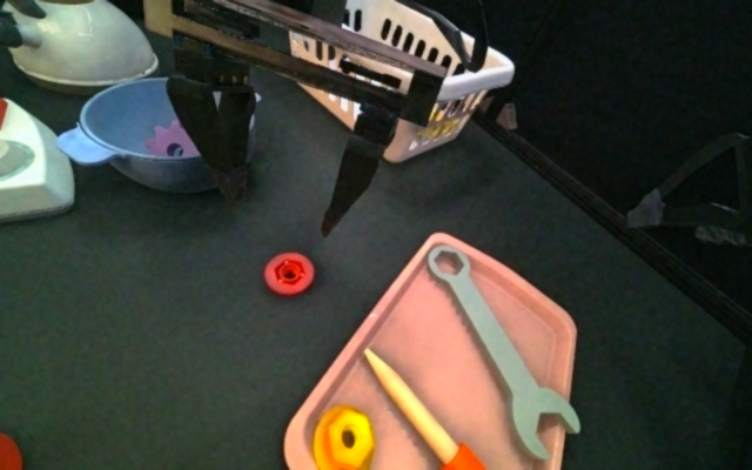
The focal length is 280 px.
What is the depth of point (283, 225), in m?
0.253
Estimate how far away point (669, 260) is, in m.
0.328
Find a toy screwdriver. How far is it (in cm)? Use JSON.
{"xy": [442, 447], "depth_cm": 15.8}
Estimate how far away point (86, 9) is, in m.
0.272
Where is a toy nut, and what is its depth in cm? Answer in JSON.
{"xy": [323, 438], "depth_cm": 15.5}
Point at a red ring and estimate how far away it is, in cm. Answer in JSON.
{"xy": [270, 277], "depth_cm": 20.5}
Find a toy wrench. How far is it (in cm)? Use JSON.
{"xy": [463, 291], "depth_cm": 23.5}
